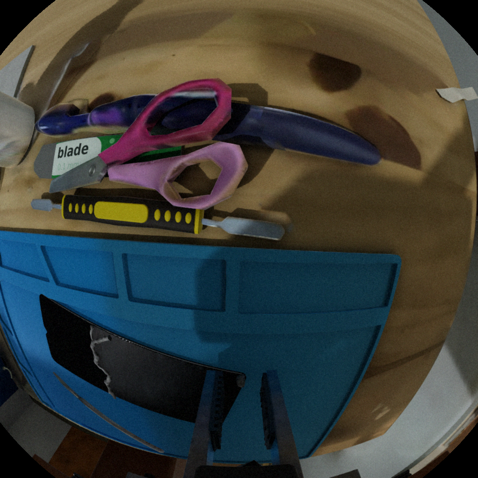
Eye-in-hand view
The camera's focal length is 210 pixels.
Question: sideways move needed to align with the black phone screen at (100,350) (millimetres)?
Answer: From here, 99 millimetres to the left.

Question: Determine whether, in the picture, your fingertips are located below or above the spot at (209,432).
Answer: In the picture, the fingertips are above the spot at (209,432).

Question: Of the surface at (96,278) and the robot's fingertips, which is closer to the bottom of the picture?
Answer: The robot's fingertips are closer to the bottom edge than the surface at (96,278).

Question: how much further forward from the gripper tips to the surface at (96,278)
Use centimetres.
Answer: I'd say 1.2 centimetres.

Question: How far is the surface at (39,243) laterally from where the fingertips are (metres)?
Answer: Around 0.140 metres to the left.

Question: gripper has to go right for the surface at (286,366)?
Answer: yes

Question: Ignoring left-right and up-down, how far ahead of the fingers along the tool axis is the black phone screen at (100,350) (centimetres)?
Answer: Still 0.8 centimetres.

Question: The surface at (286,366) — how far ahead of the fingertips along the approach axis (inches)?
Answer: 0.4 inches ahead.

